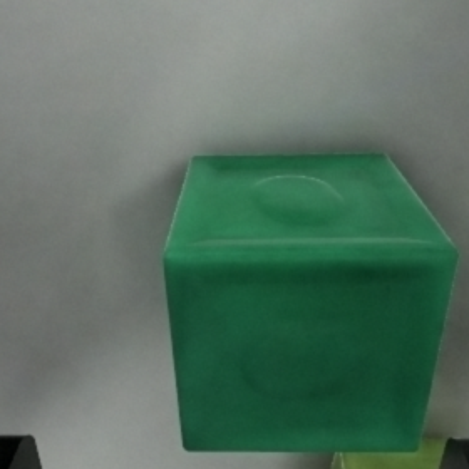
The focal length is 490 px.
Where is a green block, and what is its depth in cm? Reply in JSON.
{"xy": [327, 277], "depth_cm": 9.1}
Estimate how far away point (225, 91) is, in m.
0.13
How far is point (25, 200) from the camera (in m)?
0.15
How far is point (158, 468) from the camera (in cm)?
19.9
